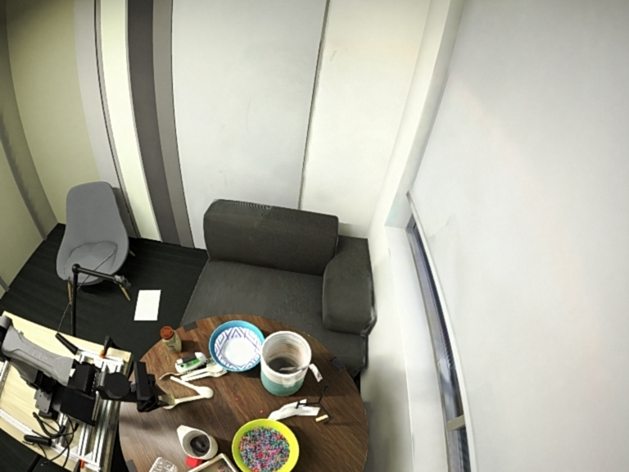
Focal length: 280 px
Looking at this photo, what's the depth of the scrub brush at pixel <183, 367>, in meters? 0.73 m
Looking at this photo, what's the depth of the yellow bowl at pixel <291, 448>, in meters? 0.60 m
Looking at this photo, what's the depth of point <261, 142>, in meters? 1.77 m
